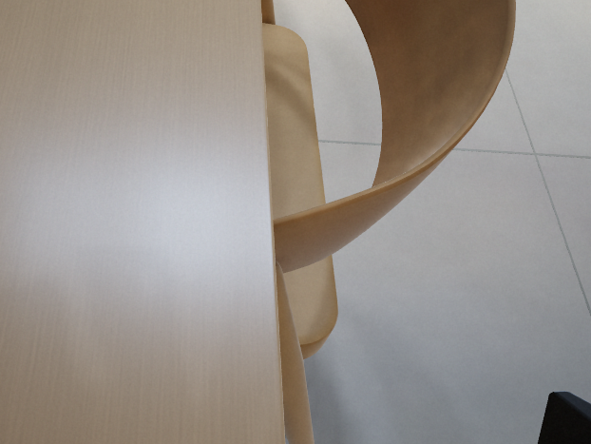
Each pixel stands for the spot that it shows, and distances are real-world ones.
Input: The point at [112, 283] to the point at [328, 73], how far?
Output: Around 4.0 feet.
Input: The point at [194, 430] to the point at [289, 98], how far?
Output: Around 1.9 feet.
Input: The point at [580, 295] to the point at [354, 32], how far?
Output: Around 2.6 feet.
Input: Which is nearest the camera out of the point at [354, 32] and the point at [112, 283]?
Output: The point at [112, 283].
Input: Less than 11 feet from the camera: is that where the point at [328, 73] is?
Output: Yes.
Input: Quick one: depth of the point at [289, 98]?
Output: Around 2.5 feet.
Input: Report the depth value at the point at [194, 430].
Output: Around 0.8 feet.
